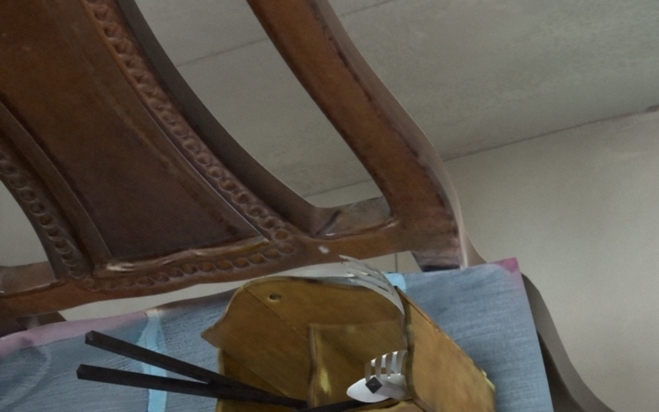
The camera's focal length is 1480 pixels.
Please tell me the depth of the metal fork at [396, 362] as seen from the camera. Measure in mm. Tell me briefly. Around 850 mm.
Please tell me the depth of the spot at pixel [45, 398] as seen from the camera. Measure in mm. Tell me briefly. Around 1189 mm.
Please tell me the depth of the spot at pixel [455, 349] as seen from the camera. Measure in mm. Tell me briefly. Around 978 mm.
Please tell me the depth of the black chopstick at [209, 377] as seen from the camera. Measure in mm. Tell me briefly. Around 947 mm.
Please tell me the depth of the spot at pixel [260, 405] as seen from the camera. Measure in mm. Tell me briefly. Around 1003 mm.
